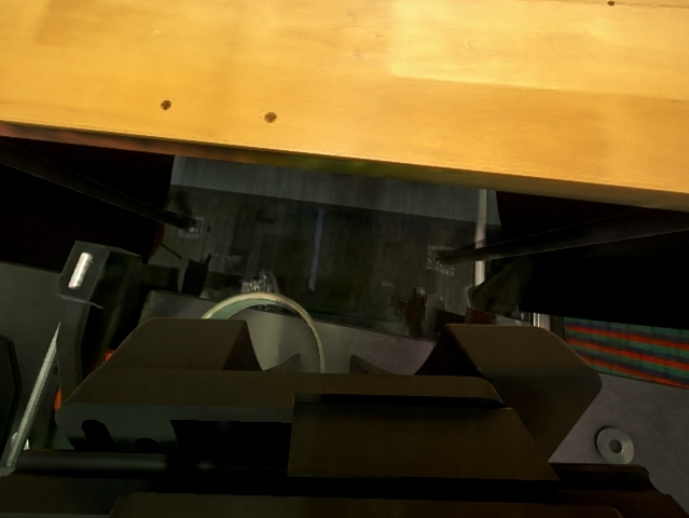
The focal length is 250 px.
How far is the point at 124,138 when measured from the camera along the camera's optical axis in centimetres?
16.9

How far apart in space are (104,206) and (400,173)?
0.974 meters

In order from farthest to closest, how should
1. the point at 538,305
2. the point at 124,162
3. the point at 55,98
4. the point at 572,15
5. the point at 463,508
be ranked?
1. the point at 538,305
2. the point at 124,162
3. the point at 572,15
4. the point at 55,98
5. the point at 463,508

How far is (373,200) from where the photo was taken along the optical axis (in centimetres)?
106.1

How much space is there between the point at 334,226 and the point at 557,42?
34.40 inches

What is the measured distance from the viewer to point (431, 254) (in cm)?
105.7

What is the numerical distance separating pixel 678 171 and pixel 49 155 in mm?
1047

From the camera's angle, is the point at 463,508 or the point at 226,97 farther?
the point at 226,97

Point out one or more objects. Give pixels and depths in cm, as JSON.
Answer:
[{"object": "washer", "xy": [623, 440], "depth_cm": 18.0}, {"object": "ring", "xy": [229, 308], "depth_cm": 15.5}]

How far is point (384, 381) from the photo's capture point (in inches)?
1.48

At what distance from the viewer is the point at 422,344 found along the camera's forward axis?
17.9cm

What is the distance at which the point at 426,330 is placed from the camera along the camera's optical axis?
22.3cm

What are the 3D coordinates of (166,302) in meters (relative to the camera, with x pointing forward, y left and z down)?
(0.168, 0.127, 0.030)

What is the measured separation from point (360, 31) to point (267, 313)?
0.721ft

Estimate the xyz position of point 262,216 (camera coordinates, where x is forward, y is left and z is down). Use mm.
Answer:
(1021, 356, -185)

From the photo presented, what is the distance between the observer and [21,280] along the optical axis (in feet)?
0.530

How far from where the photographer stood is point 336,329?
0.577 feet

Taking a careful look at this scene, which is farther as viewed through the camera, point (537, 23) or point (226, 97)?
point (537, 23)
